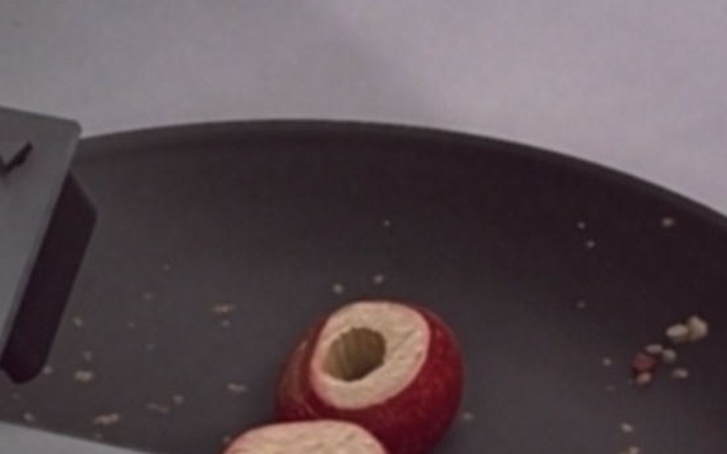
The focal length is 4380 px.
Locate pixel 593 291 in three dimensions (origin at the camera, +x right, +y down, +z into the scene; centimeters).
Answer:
(3.5, 1.0, 67.1)

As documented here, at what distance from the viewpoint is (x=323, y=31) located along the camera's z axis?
76.3 cm

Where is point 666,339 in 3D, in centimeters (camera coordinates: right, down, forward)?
(4.6, 1.7, 66.1)

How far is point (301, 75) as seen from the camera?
752 mm

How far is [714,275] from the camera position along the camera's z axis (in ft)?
2.187

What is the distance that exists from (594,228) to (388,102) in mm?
75

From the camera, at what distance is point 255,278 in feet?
2.240

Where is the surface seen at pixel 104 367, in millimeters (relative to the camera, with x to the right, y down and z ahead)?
(-40, 21, 670)

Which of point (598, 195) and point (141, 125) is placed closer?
point (598, 195)

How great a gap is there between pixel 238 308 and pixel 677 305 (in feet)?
0.225

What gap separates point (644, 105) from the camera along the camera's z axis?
0.739 metres

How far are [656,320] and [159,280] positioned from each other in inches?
3.10

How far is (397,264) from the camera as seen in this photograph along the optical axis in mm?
682

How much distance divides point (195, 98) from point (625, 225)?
10.1 cm

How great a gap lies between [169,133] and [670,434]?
104mm

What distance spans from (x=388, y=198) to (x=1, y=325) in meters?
0.224

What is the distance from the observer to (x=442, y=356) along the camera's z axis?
0.644 m

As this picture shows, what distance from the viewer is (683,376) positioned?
0.654 m

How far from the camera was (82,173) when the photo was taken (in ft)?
2.281
